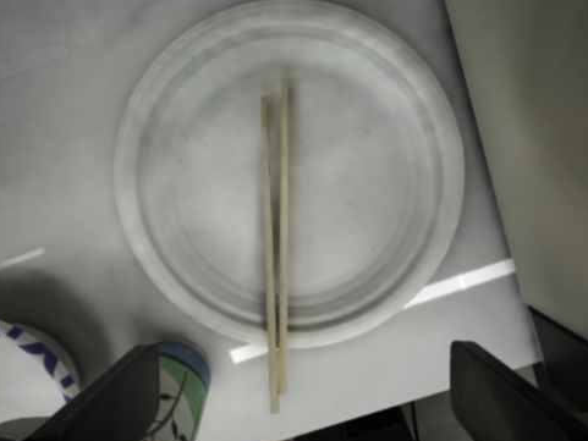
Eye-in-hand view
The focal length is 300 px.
From where this photo was taken, how far away is the wooden chopstick at pixel (282, 281)?
A) 200 mm
B) 394 mm
C) 101 mm
D) 51 mm

A

From where this photo was taken, how far away is the wooden chopsticks at pixel (264, 100)?
A) 196 mm
B) 360 mm

A

From where this photo was taken, how far away is pixel (284, 49)?
A) 102 mm
B) 186 mm

B

From where this photo was taken, how far away is pixel (100, 55)?
A) 200 mm
B) 94 mm

A

From where this photo was taken, how far away is pixel (564, 326)?
A) 92 mm
B) 184 mm

B

From where this photo was taken, how far away is pixel (300, 15)?
A) 111 mm
B) 170 mm
C) 73 mm

B

Estimate how far from the lens pixel (382, 374) is.
A) 110 mm
B) 51 mm
C) 236 mm

C

I need to know: is pixel (400, 270) over 300 mm from the camera?
A) No
B) Yes

A

